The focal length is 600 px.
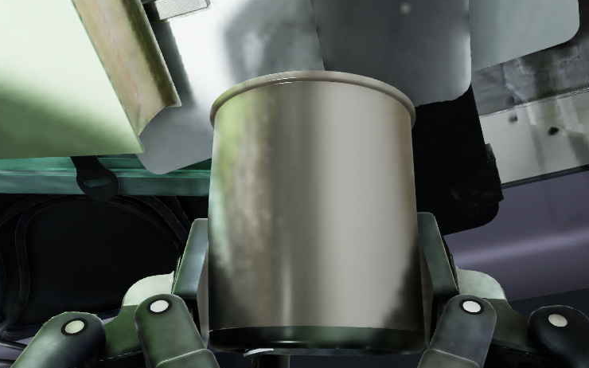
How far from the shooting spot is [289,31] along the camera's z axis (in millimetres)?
245

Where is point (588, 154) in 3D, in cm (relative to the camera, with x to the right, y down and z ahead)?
(71.6, -7.3, 145.0)

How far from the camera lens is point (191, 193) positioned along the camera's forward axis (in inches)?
12.08

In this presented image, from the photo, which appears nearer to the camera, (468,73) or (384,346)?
(384,346)

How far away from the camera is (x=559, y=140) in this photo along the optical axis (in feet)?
4.695

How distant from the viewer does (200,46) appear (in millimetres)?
250

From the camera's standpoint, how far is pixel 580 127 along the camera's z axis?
1406mm

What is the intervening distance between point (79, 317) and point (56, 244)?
289mm

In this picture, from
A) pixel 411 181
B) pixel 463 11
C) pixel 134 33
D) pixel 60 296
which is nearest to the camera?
pixel 411 181

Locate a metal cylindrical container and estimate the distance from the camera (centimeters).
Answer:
(282, 195), 15.0 centimeters

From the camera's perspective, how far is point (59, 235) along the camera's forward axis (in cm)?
40.1

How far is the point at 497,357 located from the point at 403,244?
0.117 ft

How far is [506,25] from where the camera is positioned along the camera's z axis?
0.242 meters

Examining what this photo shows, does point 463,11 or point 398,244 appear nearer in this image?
point 398,244

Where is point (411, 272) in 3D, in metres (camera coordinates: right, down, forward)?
(0.030, 0.023, 0.156)

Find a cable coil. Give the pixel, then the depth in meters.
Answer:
(175, 225), 0.375 meters

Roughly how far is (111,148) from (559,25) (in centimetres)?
18.5

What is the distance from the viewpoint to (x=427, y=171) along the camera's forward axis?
1.167 feet

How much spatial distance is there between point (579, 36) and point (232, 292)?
4.344ft

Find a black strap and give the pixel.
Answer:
(103, 192)
